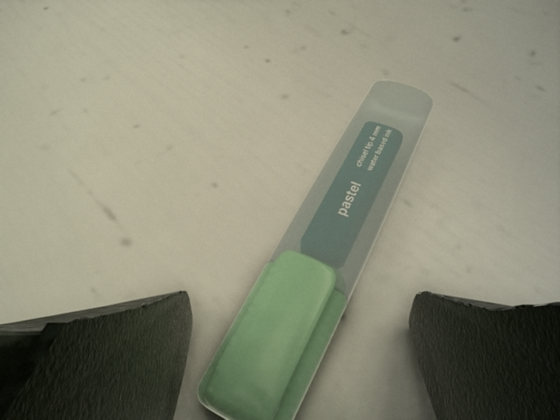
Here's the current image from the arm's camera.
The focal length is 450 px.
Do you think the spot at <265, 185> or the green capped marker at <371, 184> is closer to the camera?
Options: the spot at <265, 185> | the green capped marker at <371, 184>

the green capped marker at <371, 184>

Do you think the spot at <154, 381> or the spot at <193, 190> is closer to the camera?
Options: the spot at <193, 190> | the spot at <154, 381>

the spot at <154, 381>

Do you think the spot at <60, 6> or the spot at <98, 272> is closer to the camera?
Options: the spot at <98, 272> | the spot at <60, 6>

the spot at <98, 272>

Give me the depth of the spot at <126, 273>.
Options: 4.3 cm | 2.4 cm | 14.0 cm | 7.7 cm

14.0 cm

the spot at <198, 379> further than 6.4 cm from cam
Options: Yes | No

Yes

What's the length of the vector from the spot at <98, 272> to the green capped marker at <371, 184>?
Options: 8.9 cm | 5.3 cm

8.9 cm

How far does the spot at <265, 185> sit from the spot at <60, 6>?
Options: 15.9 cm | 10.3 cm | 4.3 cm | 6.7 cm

15.9 cm

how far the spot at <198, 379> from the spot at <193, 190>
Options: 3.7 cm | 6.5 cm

6.5 cm

